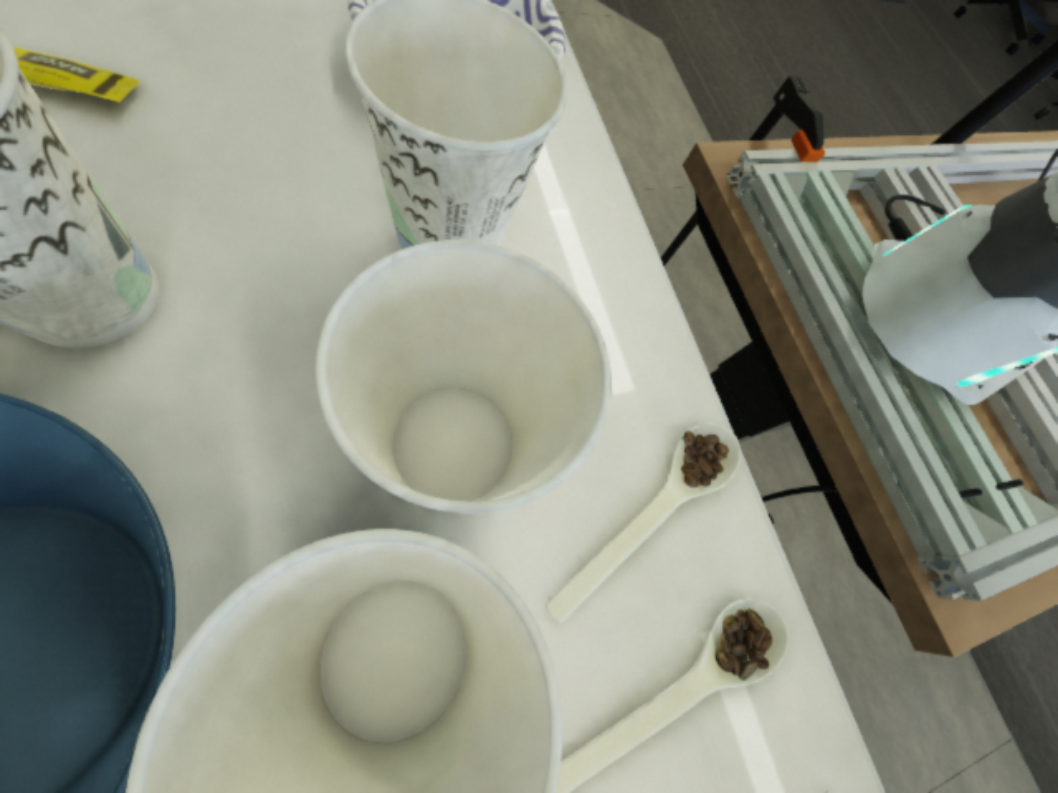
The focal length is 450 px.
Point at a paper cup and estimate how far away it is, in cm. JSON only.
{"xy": [480, 410], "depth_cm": 23.7}
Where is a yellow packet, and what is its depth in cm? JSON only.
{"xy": [76, 76], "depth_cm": 25.9}
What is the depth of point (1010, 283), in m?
0.35
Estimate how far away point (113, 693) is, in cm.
17.4
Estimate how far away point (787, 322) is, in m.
0.50
